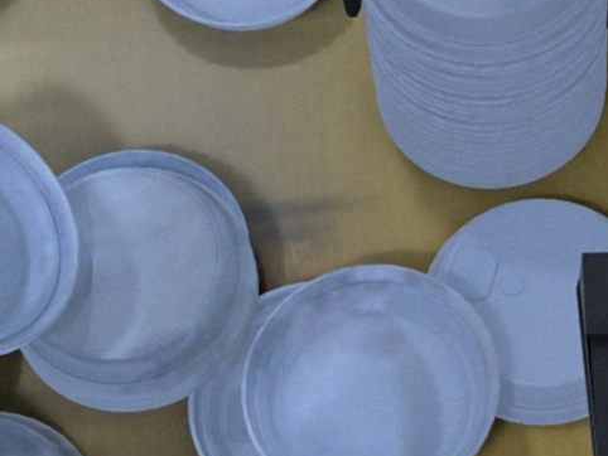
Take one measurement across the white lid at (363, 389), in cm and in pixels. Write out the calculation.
Actual size ≈ 8.5 cm
Edge pixels: (254, 444), (486, 329)
Size in the image = √((486 − 254)² + (444 − 329)²) = 259 px
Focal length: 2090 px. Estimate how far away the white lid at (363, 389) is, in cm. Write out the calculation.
Depth = focal length × actual size / size in the image = 2090 × 8.5 / 259 = 68.6 cm
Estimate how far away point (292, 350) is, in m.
0.705
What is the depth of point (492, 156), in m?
0.733
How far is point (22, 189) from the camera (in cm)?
69.1
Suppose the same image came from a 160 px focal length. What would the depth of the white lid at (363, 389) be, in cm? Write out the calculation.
Depth = focal length × actual size / size in the image = 160 × 8.5 / 259 = 5.3 cm
